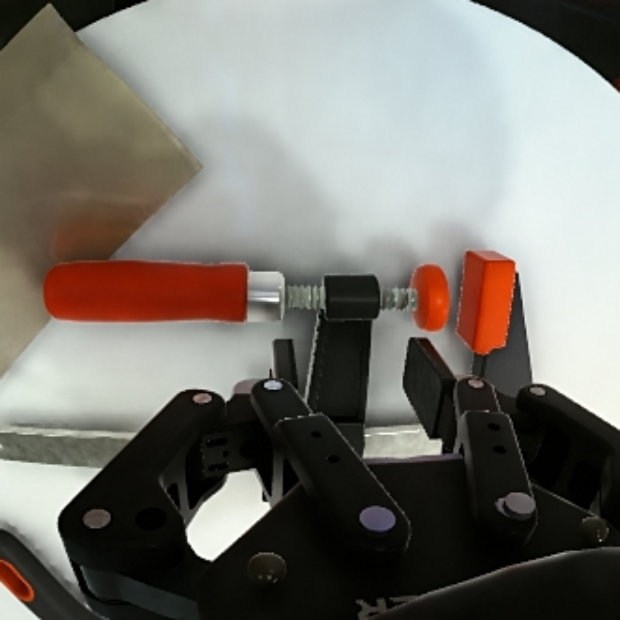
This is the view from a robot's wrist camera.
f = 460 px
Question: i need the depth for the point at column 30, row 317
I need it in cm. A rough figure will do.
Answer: 18 centimetres.

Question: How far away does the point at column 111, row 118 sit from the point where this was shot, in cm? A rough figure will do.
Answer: 15 centimetres.

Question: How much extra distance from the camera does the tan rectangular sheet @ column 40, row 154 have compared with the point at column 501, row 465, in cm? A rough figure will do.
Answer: 7 centimetres.

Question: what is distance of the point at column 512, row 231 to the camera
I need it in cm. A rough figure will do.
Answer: 19 centimetres.

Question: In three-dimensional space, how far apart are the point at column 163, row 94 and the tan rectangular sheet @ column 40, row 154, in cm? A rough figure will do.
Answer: 5 centimetres.

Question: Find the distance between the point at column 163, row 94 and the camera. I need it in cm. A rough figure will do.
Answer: 16 centimetres.

